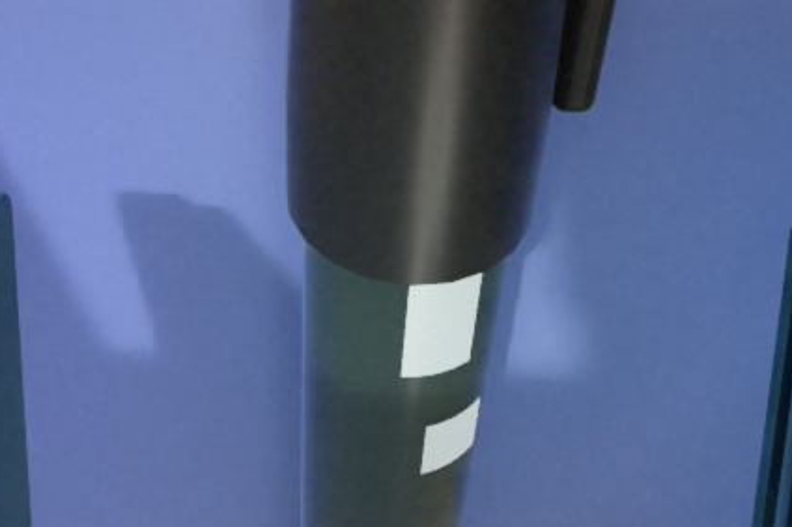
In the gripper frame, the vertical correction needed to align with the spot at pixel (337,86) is 0.6 in up.
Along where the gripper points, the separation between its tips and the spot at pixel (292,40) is 0.6 in.
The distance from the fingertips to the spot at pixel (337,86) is 0.8 in.
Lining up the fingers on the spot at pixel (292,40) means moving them 0.3 in to the left and 0.7 in up.
